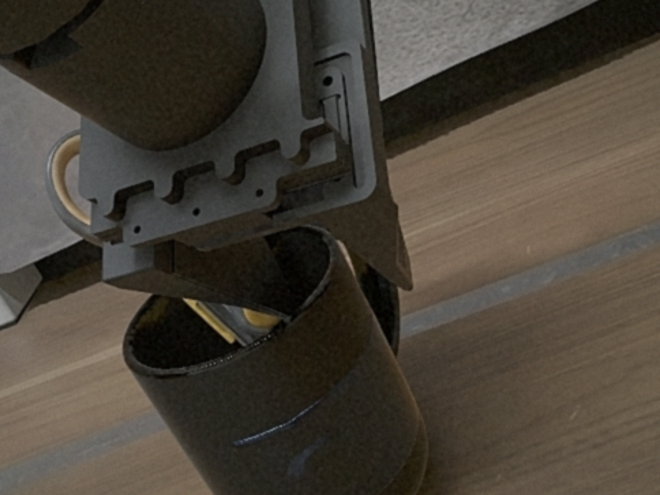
more distant of pixel column 537, row 265 / the scissors at column 64, row 199:
Pixel column 537, row 265.
depth reading for pixel column 281, row 156:
22 cm.
greater camera distance (pixel column 426, row 25, pixel column 100, row 284):
Pixel column 100, row 284.
pixel column 101, row 385 observed depth:
53 cm.
pixel column 93, row 209 camera distance:
24 cm.
pixel column 246, row 472 depth estimate:
30 cm.
